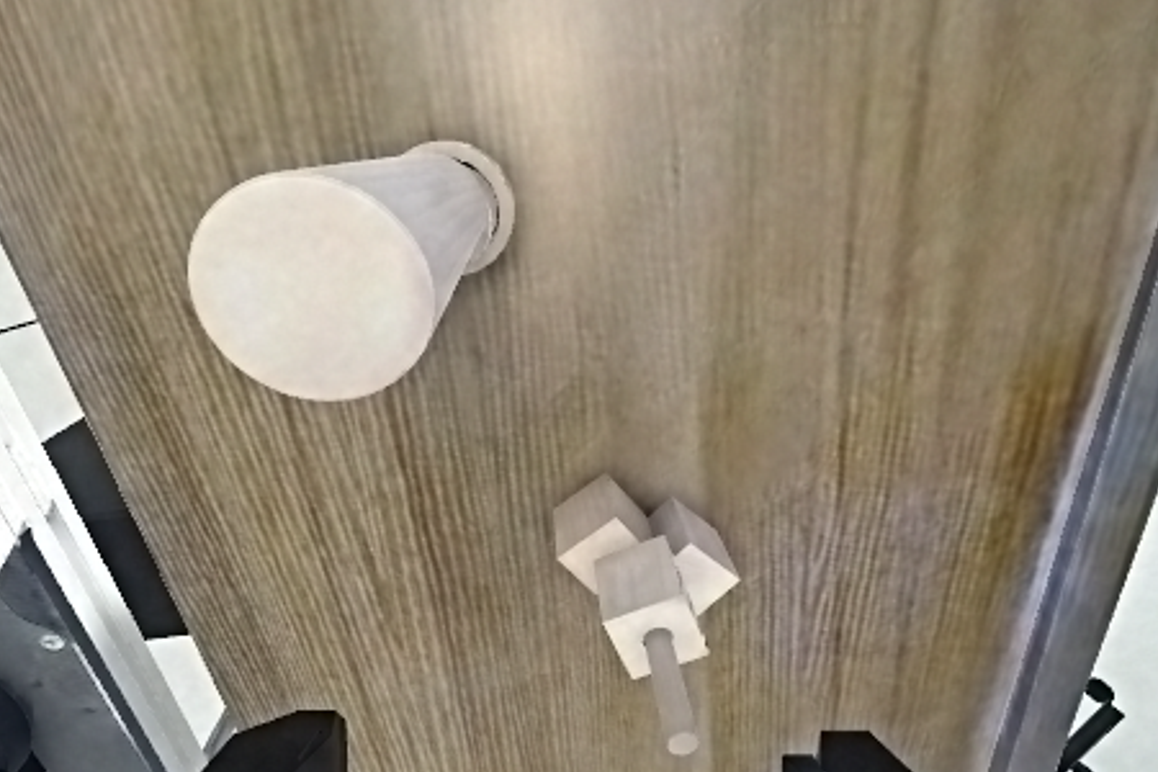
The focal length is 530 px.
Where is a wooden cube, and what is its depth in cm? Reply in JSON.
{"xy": [600, 515], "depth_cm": 20.1}
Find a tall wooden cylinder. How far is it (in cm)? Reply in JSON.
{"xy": [317, 310], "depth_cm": 6.7}
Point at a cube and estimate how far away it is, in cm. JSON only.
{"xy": [662, 600], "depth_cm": 17.3}
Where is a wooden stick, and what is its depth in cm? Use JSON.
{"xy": [662, 644], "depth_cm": 17.2}
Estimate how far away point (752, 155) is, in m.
0.181
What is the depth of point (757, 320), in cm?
20.3
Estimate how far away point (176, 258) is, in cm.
17.9
